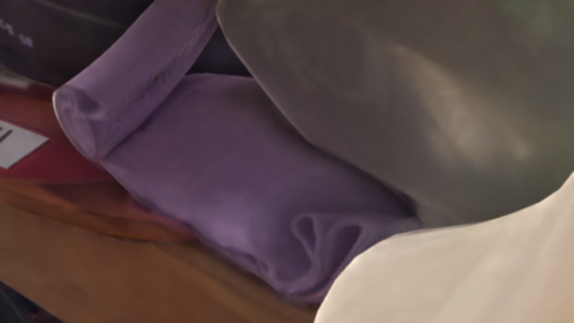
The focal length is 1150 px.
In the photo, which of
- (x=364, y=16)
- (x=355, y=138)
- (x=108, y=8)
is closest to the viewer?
(x=364, y=16)

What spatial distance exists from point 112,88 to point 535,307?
157 mm

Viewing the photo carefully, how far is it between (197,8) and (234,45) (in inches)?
0.68

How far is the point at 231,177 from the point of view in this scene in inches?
11.89

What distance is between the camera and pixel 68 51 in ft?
1.10

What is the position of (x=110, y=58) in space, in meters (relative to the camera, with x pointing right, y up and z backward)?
(-0.046, 0.027, -0.303)

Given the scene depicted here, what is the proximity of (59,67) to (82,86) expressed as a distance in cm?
4.5

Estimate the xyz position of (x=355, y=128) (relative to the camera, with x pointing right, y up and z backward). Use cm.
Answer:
(1.8, 0.8, -29.7)

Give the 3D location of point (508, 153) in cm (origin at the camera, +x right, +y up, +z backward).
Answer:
(5.4, 0.2, -28.1)

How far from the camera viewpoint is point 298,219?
294mm

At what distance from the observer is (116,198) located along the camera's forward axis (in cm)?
30.5

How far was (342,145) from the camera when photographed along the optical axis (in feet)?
0.99

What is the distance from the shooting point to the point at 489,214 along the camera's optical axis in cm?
29.6

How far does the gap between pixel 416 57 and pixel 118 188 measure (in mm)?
90

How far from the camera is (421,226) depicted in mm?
306

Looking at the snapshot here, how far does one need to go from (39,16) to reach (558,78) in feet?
0.50

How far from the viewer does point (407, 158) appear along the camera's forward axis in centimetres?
29.6

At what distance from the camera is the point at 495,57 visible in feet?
0.88

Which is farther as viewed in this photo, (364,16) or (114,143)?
(114,143)

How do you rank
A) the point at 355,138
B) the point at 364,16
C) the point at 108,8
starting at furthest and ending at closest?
1. the point at 108,8
2. the point at 355,138
3. the point at 364,16

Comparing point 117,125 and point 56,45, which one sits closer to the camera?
point 117,125

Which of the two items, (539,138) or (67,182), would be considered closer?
(539,138)

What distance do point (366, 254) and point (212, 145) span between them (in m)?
0.07
